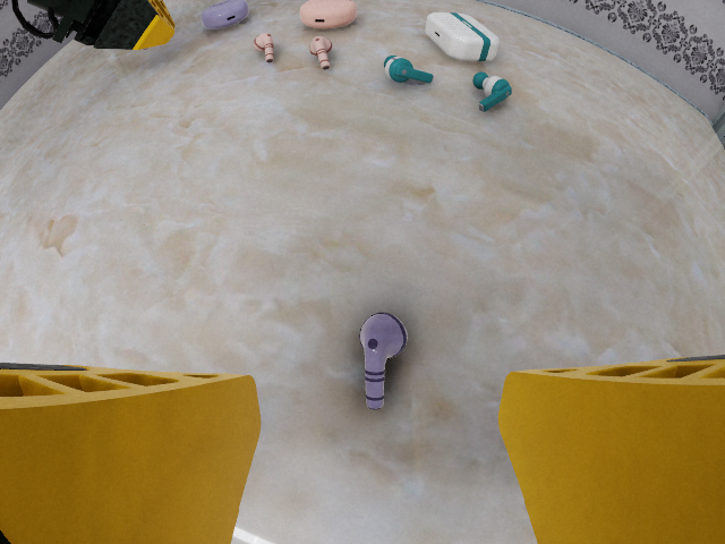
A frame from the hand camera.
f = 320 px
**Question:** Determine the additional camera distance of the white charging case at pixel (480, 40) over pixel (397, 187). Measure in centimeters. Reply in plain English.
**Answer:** Approximately 3.8 cm.

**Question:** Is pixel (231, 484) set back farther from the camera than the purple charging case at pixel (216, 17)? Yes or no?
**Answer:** No

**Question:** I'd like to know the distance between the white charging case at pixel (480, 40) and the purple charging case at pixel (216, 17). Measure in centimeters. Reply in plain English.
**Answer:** About 24.1 cm, straight-line.

